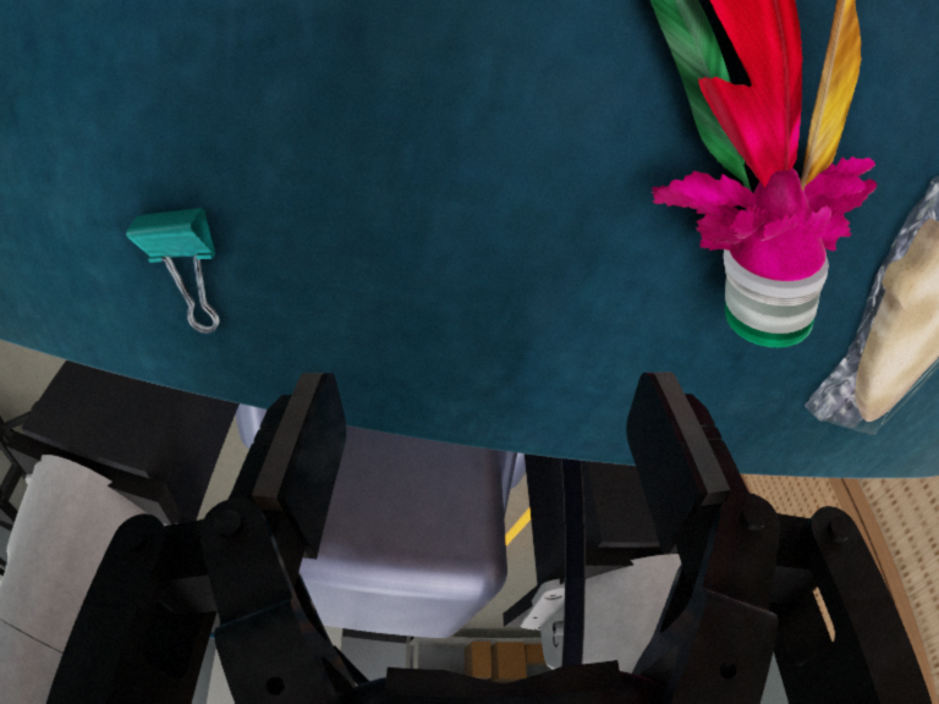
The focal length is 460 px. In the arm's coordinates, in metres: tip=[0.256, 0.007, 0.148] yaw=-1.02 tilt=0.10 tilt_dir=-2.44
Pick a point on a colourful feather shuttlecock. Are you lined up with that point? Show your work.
Colourful feather shuttlecock: pixel (756, 128)
Where the gripper would land: (479, 250)
Gap right in the picture ≈ 0.081 m
Gap up in the picture ≈ 0.059 m
Picture right, in the arm's axes = (cos(yaw), sin(yaw)) = (cos(-1.02), sin(-1.02)) = (0.523, -0.852)
Picture up, in the arm's axes = (-sin(yaw), cos(yaw)) = (0.852, 0.523)
Move = gap right × picture right + gap up × picture up = 0.081 × (0.523, -0.852) + 0.059 × (0.852, 0.523) = (0.093, -0.038) m
Goal = tip + move = (0.256, 0.007) + (0.093, -0.038) = (0.349, -0.031) m
Distance to move = √(0.093² + (-0.038)²) = 0.100 m
Lined up (within 0.02 m)? 0.100 ≥ 0.02, so no
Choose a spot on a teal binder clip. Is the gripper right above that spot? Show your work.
Teal binder clip: pixel (150, 237)
Where the gripper would land: (479, 250)
Gap right in the picture ≈ -0.123 m
Gap up in the picture ≈ 0.019 m
Picture right, in the arm's axes = (cos(yaw), sin(yaw)) = (cos(-1.02), sin(-1.02)) = (0.523, -0.852)
Picture up, in the arm's axes = (-sin(yaw), cos(yaw)) = (0.852, 0.523)
Move = gap right × picture right + gap up × picture up = -0.123 × (0.523, -0.852) + 0.019 × (0.852, 0.523) = (-0.048, 0.115) m
Goal = tip + move = (0.256, 0.007) + (-0.048, 0.115) = (0.208, 0.122) m
Distance to move = √((-0.048)² + 0.115²) = 0.125 m
Lined up (within 0.02 m)? 0.125 ≥ 0.02, so no
